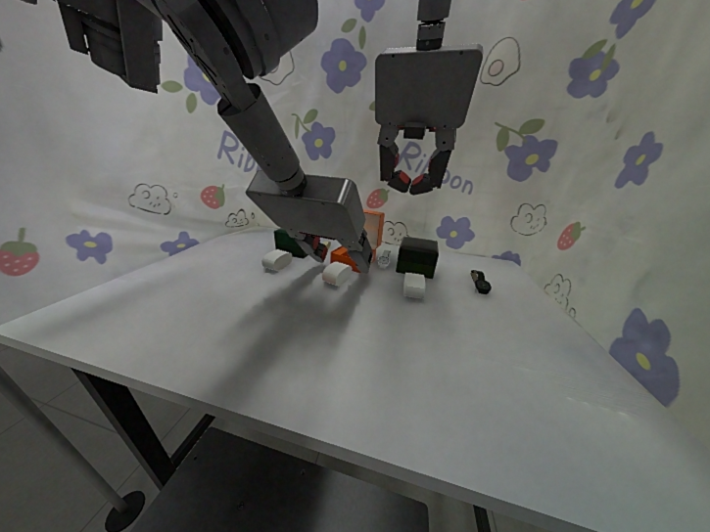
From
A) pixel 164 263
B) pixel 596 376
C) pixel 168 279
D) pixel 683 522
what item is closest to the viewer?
pixel 683 522

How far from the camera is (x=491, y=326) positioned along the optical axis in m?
0.439

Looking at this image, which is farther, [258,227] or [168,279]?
[258,227]

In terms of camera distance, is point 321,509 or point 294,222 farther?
point 321,509

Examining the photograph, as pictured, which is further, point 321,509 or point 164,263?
point 164,263

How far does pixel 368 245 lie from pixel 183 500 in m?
0.612

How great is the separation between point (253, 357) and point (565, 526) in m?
0.383

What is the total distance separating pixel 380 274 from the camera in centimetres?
59.9

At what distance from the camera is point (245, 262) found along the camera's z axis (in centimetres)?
61.2

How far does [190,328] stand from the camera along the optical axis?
0.379 meters

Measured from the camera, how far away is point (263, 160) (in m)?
0.243

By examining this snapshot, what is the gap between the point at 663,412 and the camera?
30.9 cm

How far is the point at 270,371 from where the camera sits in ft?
1.042

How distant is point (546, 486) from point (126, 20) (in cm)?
69.9

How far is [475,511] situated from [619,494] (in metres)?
0.619

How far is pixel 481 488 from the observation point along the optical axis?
0.224 meters

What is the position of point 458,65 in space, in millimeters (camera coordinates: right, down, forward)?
(166, -331, 352)

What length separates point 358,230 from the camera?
36.3 centimetres

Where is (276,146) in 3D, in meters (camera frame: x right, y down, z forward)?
(-0.089, -0.134, 0.235)

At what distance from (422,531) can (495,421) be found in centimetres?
32.7

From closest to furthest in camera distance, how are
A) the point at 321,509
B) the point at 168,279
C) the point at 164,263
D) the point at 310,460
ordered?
the point at 321,509, the point at 168,279, the point at 164,263, the point at 310,460

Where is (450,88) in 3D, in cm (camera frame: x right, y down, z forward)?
(16.4, -31.3, 37.8)

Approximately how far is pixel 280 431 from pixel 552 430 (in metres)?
0.325
